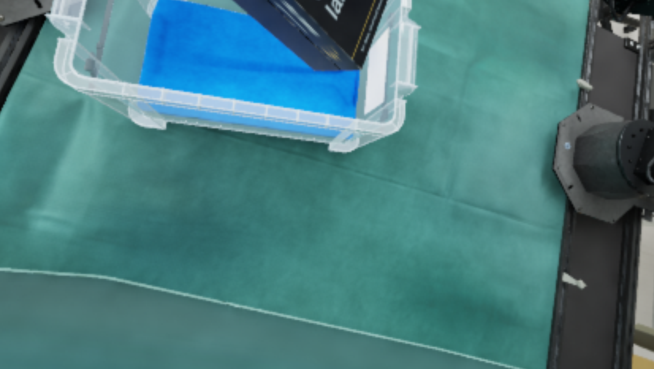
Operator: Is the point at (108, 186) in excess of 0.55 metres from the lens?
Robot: Nope.
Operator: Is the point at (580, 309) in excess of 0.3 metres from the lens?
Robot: Yep.
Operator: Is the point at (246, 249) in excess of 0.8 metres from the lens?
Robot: Nope.
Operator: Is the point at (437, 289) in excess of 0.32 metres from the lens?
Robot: Yep.
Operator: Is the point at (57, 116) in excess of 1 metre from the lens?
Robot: Nope.
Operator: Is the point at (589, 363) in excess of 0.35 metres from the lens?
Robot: Yep.
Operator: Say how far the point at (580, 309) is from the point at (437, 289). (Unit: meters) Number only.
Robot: 0.285
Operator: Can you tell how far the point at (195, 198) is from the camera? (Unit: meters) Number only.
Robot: 0.445
